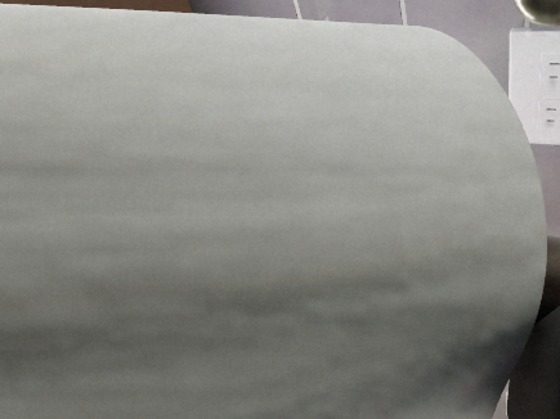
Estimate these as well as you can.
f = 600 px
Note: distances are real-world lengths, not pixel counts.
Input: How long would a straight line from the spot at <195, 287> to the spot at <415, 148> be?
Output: 3.0 cm
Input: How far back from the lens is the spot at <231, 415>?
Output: 6.6 cm
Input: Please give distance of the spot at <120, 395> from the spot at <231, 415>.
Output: 1.2 cm
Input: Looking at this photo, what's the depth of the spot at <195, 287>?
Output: 6.4 cm
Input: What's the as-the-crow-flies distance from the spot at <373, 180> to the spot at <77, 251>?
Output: 3.3 cm
